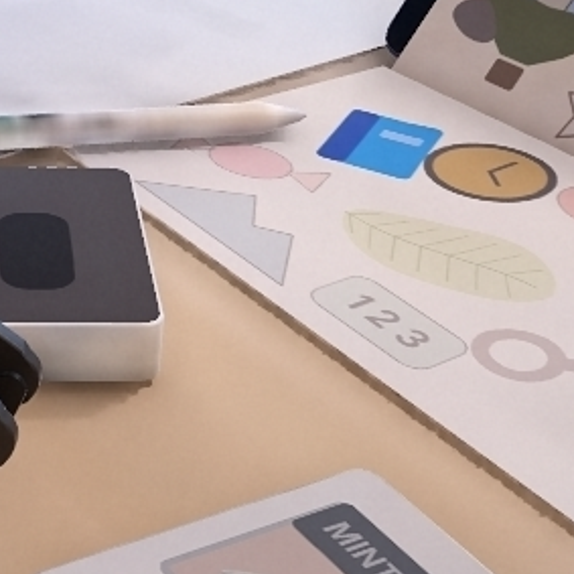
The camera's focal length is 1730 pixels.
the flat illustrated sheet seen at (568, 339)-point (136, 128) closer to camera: flat illustrated sheet seen at (568, 339)
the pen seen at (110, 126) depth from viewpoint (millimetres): 541
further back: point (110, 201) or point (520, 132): point (520, 132)
